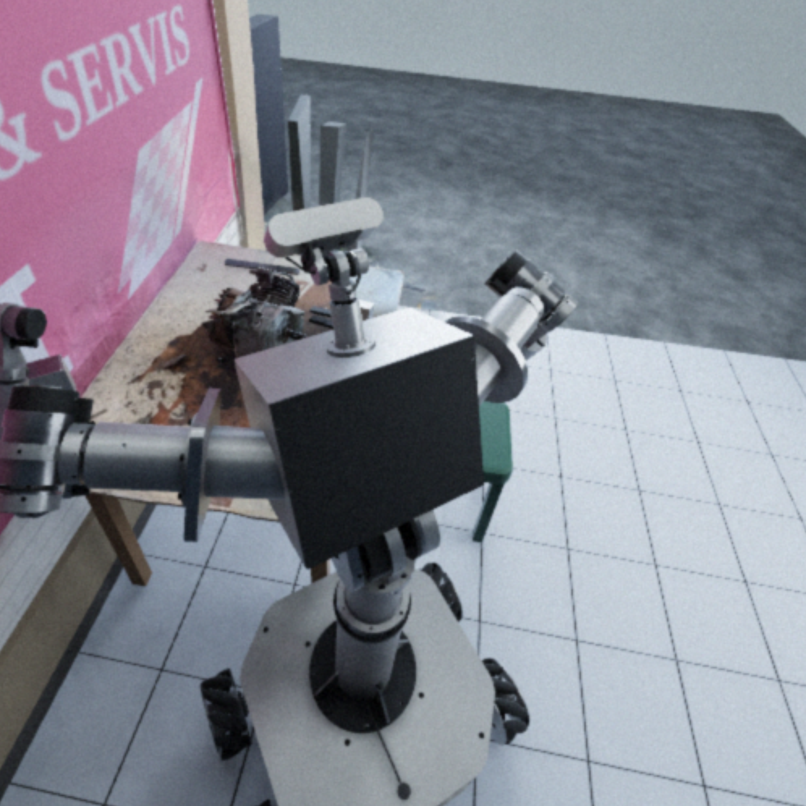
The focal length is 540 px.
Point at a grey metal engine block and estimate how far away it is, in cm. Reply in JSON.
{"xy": [237, 330], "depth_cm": 140.6}
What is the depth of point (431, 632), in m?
1.349
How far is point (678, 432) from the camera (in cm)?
231.0
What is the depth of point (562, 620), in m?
1.699
